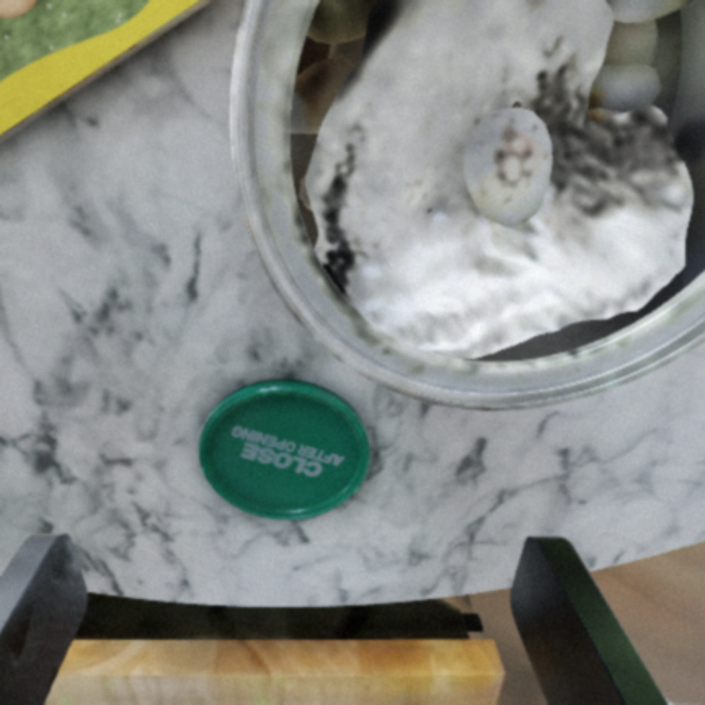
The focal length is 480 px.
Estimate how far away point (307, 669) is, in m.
0.402
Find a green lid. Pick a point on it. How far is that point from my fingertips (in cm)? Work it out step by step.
Where the fingertips would meet: pixel (301, 514), depth ≈ 10.4 cm
Green lid: pixel (286, 426), depth ≈ 23.6 cm
Forward = object depth − fingertip depth = 23.6 − 10.4 = 13.2 cm
Right of the fingertips ≈ -1.0 cm
Down from the fingertips ≈ 0.1 cm
Straight-line distance = √(forward² + right² + down²) = √(13.2² + (-1.0)² + 0.1²) = 13.2 cm
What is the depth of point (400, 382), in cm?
8.1
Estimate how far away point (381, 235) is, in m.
0.095
